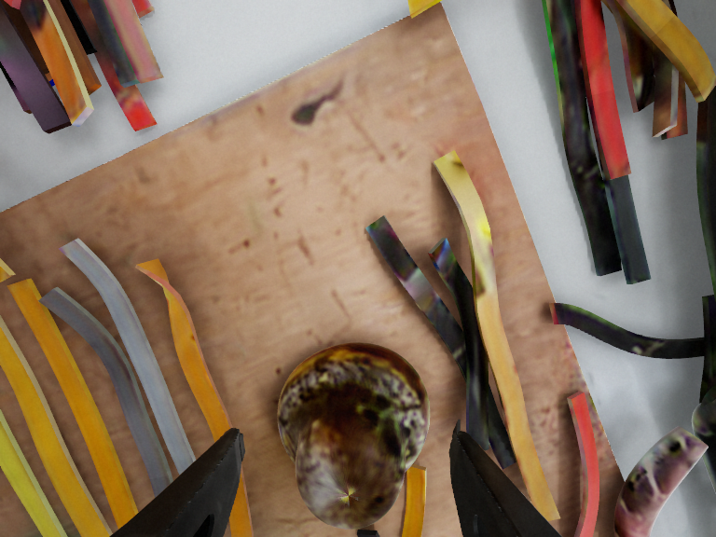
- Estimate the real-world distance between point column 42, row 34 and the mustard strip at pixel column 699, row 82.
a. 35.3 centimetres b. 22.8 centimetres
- b
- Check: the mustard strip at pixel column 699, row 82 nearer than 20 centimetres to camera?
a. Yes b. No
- a
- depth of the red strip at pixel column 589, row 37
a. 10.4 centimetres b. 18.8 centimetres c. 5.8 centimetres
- a
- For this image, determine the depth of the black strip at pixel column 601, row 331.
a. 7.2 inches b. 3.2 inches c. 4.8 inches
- c
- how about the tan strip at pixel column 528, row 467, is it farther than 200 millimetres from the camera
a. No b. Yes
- a
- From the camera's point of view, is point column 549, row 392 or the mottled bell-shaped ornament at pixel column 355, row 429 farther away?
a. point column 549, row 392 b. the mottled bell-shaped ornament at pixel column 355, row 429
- a
